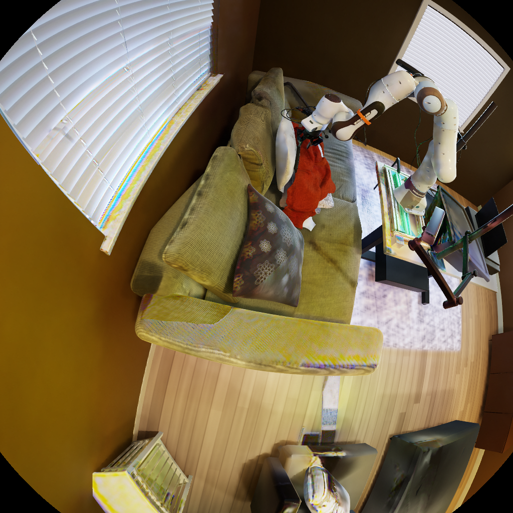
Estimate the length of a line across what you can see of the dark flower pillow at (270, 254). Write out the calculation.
Physical size ≈ 40.8 cm
Opposite edges: (264, 300), (278, 208)
Size in the image = √((278 - 264)² + (300 - 208)²) = 93 px
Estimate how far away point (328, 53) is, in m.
1.49
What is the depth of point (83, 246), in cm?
54.0
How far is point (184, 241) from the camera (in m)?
0.68
